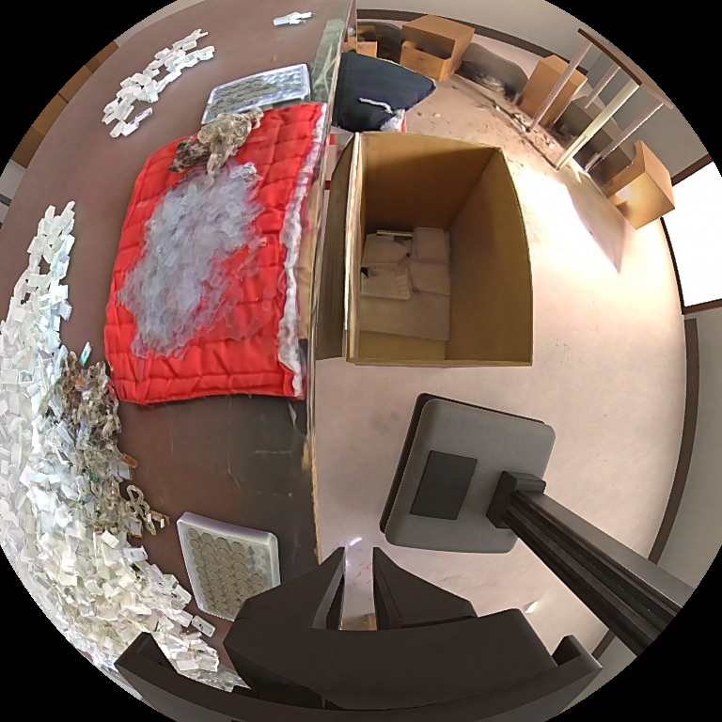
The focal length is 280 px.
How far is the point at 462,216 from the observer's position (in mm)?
711

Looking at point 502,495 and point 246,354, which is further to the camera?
point 502,495

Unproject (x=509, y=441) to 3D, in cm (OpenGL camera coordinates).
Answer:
(43.0, -23.3, -71.0)

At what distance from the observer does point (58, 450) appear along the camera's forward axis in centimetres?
17.7

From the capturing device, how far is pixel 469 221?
658 millimetres

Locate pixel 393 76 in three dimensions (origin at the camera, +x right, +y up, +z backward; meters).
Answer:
(0.087, 0.762, -0.466)

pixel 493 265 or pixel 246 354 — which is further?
pixel 493 265

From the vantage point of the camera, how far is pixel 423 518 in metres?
0.70

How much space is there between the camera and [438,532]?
27.52 inches

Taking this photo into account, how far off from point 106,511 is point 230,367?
234 mm

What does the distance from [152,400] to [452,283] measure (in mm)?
849

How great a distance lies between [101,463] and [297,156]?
13.92 inches

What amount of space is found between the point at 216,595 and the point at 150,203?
0.41m

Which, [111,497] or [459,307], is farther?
[459,307]

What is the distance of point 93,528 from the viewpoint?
0.18 meters

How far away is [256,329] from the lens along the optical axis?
0.20 metres

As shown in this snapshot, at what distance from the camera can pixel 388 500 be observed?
0.81 m

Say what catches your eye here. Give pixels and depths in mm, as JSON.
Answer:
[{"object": "large brown cardboard box", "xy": [445, 190], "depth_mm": 630}, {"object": "red quilted cloth", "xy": [231, 356], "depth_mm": 200}]
